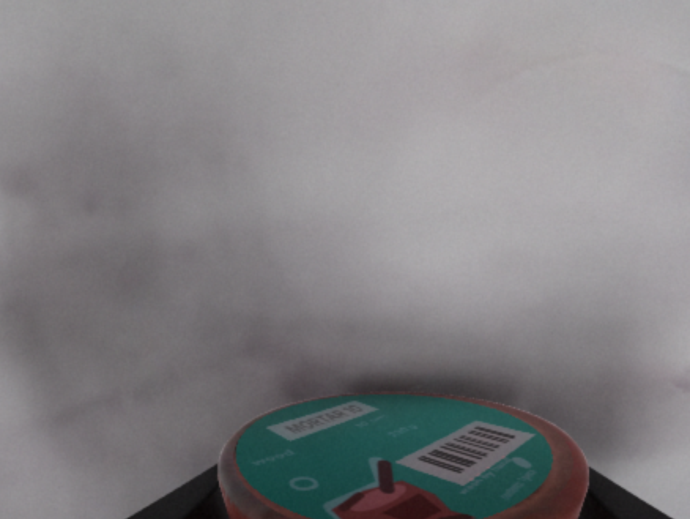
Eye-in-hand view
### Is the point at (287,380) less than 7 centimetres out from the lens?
no

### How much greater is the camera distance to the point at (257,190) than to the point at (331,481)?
approx. 4.2 centimetres

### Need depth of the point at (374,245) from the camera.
approx. 13.4 centimetres

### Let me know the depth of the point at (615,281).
approx. 13.0 centimetres

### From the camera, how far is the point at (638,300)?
approx. 13.1 centimetres

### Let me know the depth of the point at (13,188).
approx. 14.1 centimetres

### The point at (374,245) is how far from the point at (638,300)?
approx. 7.3 centimetres

